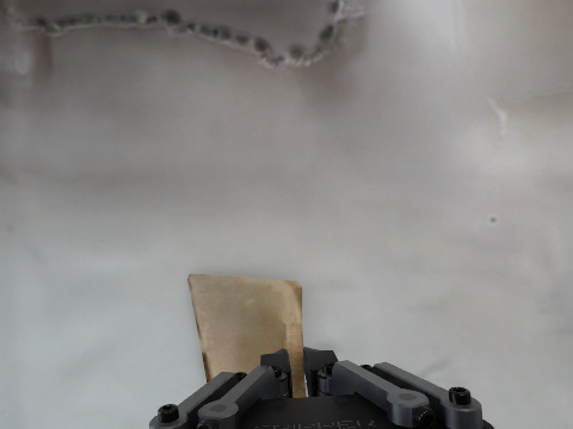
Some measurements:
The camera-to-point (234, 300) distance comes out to 25 centimetres.
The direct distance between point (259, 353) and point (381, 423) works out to 13 centimetres.
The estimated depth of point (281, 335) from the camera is 23 centimetres.
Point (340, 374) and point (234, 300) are 11 centimetres apart.
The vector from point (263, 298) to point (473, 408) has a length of 14 centimetres.
